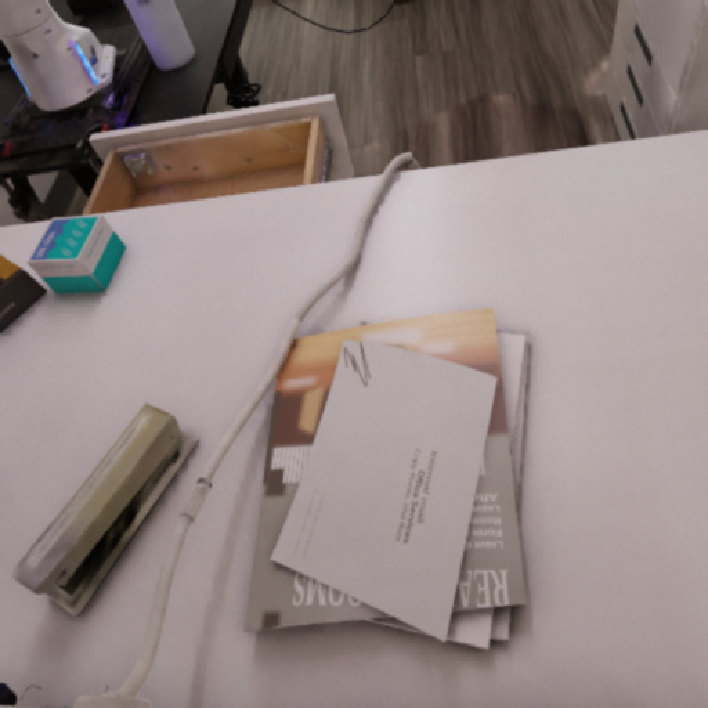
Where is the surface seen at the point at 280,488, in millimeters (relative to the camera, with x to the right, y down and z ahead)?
(-62, 113, 493)

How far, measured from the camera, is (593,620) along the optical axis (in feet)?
1.36

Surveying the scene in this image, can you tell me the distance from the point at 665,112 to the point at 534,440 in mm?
1292

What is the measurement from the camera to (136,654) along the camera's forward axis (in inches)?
18.31

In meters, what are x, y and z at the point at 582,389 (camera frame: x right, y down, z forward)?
(0.201, 0.031, 0.516)

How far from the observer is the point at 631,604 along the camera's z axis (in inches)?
16.36

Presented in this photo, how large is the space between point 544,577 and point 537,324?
0.23 meters

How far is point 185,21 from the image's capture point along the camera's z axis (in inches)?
53.92

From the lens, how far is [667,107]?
1417 millimetres

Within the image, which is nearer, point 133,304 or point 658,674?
point 658,674

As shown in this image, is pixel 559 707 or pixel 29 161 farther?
pixel 29 161

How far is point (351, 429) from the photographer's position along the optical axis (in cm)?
50.8

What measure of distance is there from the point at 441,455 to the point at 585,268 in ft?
0.84

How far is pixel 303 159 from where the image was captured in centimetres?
102.4

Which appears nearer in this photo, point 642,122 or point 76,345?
point 76,345

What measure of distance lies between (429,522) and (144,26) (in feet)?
3.83

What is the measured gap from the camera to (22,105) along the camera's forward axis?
3.985ft
